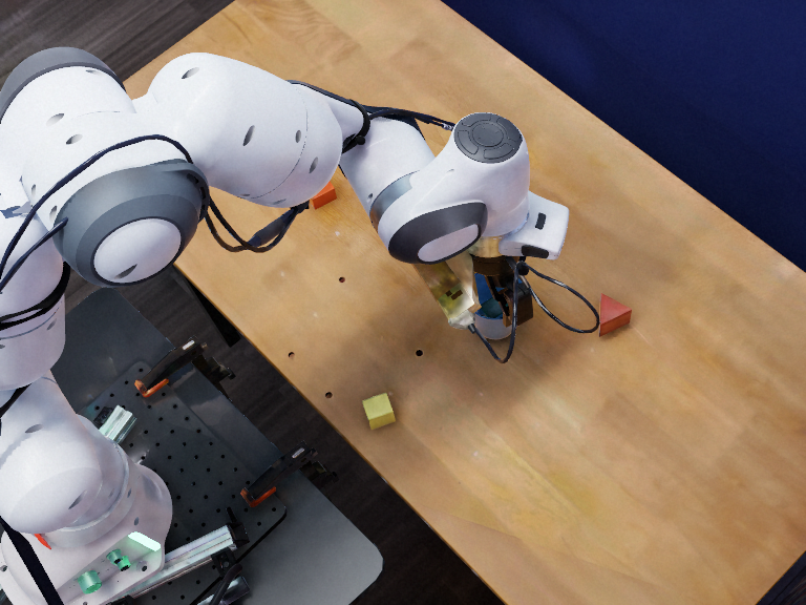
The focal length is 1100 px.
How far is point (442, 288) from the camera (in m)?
1.249
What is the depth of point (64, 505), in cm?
101.7
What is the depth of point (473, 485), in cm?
140.2
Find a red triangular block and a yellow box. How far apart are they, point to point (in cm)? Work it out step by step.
Red triangular block: at (611, 313), depth: about 144.8 cm
Yellow box: at (381, 414), depth: about 142.8 cm
Gap in the image plane: about 32.8 cm
Depth gap = 144.8 - 142.8 = 2.0 cm
Straight-line distance = sqrt(gap in the image plane^2 + depth gap^2) = sqrt(32.8^2 + 2.0^2) = 32.9 cm
